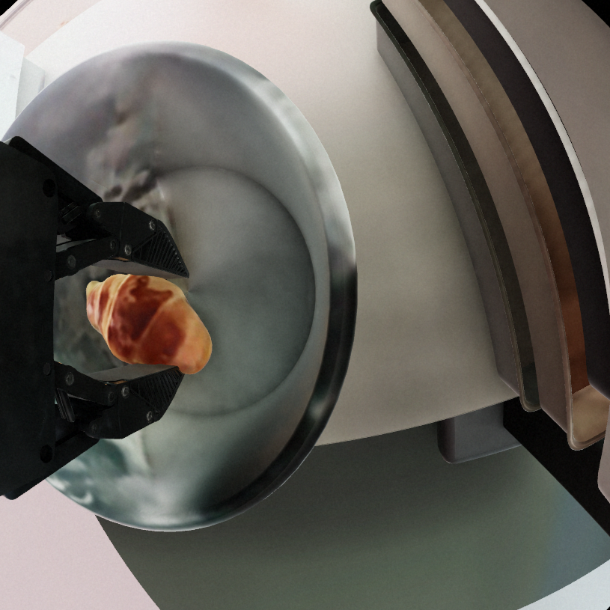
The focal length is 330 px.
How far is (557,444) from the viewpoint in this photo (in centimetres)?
58.3

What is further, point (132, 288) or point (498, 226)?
point (498, 226)

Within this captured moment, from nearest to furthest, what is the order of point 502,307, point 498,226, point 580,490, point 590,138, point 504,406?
point 590,138 < point 502,307 < point 498,226 < point 580,490 < point 504,406

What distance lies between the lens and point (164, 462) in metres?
0.159

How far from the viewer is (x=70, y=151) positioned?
148 mm

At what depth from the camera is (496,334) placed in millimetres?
281

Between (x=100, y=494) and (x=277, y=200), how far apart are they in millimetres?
202

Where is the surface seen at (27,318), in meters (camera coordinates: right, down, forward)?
(-0.065, 0.004, 0.057)

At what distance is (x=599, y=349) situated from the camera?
0.480 feet

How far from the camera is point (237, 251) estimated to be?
21.2 centimetres

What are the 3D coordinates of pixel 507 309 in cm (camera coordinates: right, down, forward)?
(16.7, 0.4, 23.5)

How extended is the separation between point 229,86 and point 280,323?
5.70 inches

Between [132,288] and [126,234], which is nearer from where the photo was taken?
[126,234]

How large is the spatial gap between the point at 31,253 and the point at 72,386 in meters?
0.051

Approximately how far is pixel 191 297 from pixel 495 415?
1.067 metres

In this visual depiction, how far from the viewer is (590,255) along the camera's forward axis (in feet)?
0.454

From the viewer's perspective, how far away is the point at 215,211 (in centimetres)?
21.2

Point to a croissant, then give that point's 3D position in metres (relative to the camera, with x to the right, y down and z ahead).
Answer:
(128, 318), at (-0.095, 0.008, 0.159)
